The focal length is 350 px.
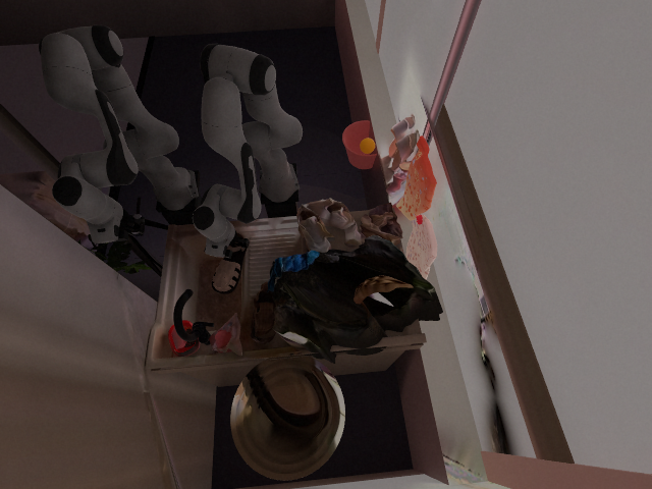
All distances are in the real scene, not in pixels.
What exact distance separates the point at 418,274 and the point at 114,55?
1156mm

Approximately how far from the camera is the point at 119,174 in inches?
35.76

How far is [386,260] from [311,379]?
0.505 meters

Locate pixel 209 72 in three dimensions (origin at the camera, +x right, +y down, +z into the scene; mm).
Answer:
(-318, -469, 951)

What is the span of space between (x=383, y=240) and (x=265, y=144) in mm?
551

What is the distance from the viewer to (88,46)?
97.8cm

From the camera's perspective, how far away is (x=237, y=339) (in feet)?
3.973

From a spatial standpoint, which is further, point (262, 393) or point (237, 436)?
point (262, 393)

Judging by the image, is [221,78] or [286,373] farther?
[286,373]

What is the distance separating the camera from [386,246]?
1242 mm

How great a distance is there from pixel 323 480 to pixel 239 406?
0.862m

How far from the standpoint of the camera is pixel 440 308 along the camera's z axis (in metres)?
1.322

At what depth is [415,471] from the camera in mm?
1717

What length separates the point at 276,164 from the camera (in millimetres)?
1368

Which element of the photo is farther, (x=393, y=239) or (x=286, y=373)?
(x=393, y=239)

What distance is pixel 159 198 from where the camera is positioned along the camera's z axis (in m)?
1.511

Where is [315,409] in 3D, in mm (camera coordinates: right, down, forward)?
(-38, 578, 1225)

